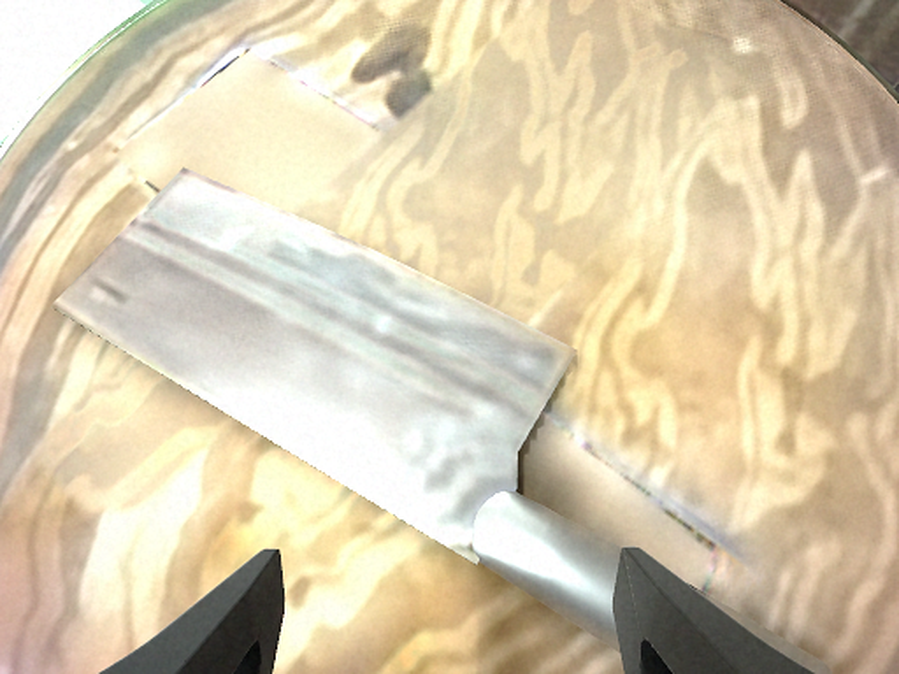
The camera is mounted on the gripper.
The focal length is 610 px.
what move, relative to the hand itself, reaches the steel cleaver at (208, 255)
Report lengths in m. Reply in plain English.
Head 0.107 m left, 0.010 m up and 0.183 m forward.
Homework: in the wrist camera image, how far above or below the gripper axis is the surface at (457, 264) in m? Reply in plain English.
0.006 m up.
In order to align with the surface at (311, 134), should the arm translate left or right? Reply in plain English.
My answer: left.
From this vantage point, how far off is the surface at (311, 134) in m? Reply in plain English.
Close to 0.299 m.
how much to nudge the hand left or right for the surface at (529, 439)
Report lengths in m. Reply in plain English.
Just about 0.033 m right.
Given the gripper's current pointing direction, how far ahead of the fingertips is the surface at (457, 264) in m? Reply in plain English.
Still 0.181 m.
From the tips of the fingers, how far forward along the approach axis is the surface at (529, 439) in m? Reply in plain English.
About 0.127 m along the axis.
